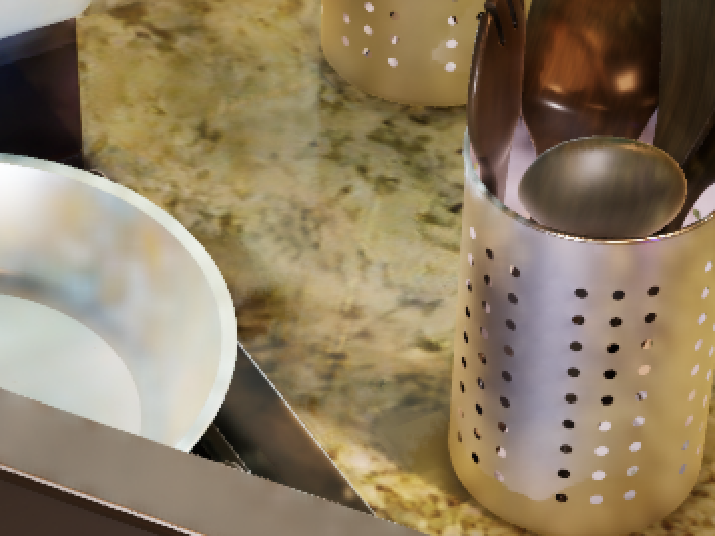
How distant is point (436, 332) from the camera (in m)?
1.471

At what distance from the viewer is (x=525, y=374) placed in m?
1.308

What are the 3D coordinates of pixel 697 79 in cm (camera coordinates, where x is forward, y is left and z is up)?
(129.3, -14.6, 8.1)

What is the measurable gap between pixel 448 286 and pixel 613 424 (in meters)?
0.201

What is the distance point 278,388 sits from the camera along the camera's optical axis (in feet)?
4.715

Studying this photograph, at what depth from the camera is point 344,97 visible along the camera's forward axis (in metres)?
1.612

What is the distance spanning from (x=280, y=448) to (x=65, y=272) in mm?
139

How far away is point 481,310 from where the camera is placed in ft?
4.300

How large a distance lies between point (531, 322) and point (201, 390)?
15.8cm

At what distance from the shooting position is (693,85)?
1.296 m

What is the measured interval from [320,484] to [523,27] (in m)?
0.239

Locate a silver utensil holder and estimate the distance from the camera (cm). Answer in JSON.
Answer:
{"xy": [667, 386], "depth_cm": 131.3}

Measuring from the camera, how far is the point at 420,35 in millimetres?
1571

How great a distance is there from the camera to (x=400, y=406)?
4.691 feet

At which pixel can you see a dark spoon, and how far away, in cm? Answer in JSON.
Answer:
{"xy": [613, 169], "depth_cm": 121.4}

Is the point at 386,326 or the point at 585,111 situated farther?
the point at 386,326

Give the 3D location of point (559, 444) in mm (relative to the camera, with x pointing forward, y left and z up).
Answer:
(1326, -88, -77)
